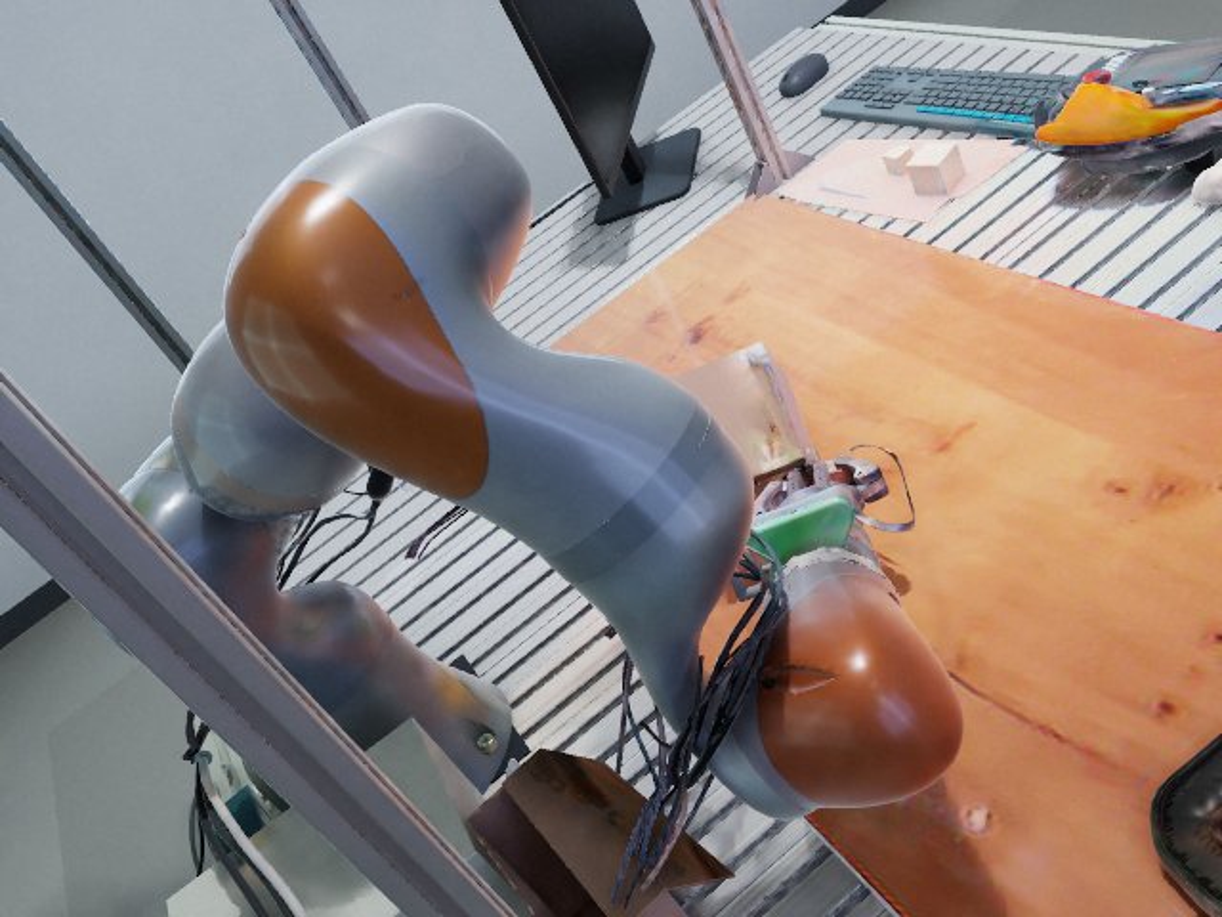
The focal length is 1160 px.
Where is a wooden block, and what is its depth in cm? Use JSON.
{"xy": [923, 170], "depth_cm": 147.6}
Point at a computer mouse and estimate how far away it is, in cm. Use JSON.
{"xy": [799, 83], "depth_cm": 190.7}
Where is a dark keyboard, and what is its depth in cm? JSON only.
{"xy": [970, 100], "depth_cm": 160.7}
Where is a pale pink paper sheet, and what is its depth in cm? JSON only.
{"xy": [890, 195], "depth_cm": 154.6}
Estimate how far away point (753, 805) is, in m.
0.75
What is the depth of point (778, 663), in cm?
71.8
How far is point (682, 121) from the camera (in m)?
2.06
